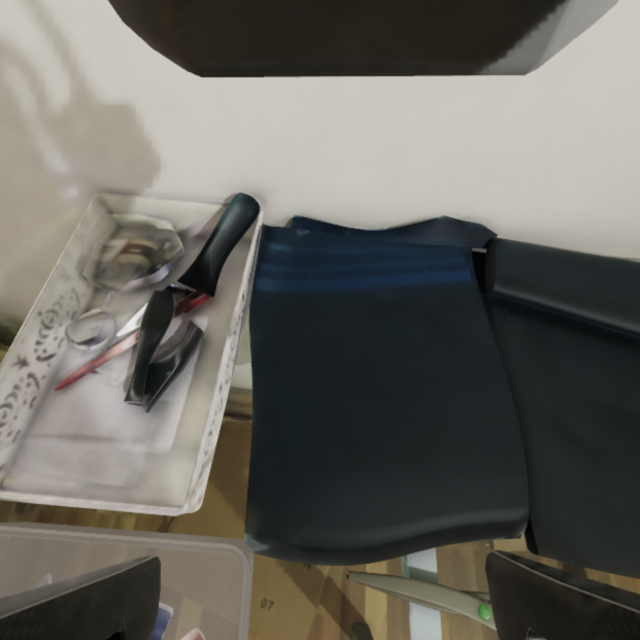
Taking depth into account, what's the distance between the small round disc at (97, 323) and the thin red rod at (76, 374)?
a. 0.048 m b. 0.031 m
a
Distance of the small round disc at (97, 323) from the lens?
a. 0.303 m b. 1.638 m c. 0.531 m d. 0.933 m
a
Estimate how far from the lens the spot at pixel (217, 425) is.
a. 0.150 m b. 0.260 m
b
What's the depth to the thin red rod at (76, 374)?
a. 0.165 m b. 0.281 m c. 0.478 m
b
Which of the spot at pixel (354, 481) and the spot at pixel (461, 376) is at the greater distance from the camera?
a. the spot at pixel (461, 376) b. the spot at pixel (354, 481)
a
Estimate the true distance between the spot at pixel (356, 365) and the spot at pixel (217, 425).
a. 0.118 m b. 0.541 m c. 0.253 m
a
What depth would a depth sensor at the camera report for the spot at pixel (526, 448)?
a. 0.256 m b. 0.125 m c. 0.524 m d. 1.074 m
a
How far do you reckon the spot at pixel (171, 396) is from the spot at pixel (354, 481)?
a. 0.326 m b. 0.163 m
b
